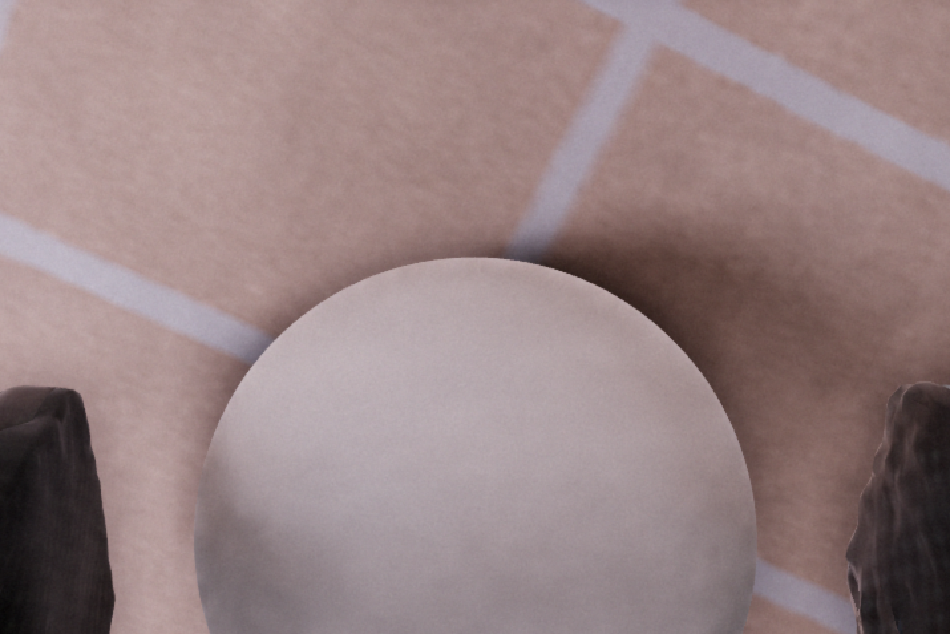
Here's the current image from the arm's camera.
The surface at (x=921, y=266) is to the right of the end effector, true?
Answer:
yes
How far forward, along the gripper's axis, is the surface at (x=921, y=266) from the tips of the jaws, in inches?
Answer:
roughly 0.7 in
